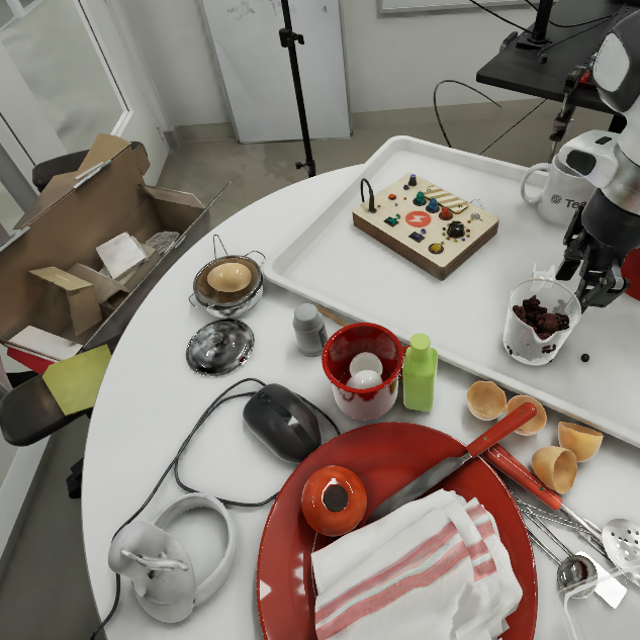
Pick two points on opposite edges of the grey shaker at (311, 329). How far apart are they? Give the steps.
Physical span ≈ 3.8 cm
Opposite edges: (295, 332), (325, 327)
Span in the image = √((325 − 295)² + (332 − 327)²) = 30 px
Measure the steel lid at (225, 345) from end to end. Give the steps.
Physical span ≈ 9.1 cm
Opposite edges: (186, 359), (253, 336)
Span in the image = √((253 − 186)² + (359 − 336)²) = 71 px
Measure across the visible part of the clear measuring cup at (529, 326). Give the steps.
Physical span ≈ 10.4 cm
Opposite edges: (512, 351), (561, 283)
Span in the image = √((561 − 512)² + (351 − 283)²) = 84 px
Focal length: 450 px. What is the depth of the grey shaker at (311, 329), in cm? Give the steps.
Depth = focal length × physical span ÷ span in the image = 450 × 3.8 ÷ 30 = 57.0 cm
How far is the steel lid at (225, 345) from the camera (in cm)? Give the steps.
Depth = focal length × physical span ÷ span in the image = 450 × 9.1 ÷ 71 = 57.7 cm
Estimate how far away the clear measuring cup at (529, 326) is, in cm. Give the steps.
Depth = focal length × physical span ÷ span in the image = 450 × 10.4 ÷ 84 = 55.7 cm
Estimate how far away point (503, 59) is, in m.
0.955
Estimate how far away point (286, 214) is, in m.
0.802
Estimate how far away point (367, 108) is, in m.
2.346
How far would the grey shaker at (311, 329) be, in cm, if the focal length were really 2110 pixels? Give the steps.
Depth = focal length × physical span ÷ span in the image = 2110 × 3.8 ÷ 30 = 267.3 cm
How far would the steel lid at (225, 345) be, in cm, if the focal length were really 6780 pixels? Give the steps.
Depth = focal length × physical span ÷ span in the image = 6780 × 9.1 ÷ 71 = 869.0 cm
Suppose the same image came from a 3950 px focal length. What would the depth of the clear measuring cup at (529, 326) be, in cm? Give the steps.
Depth = focal length × physical span ÷ span in the image = 3950 × 10.4 ÷ 84 = 489.0 cm
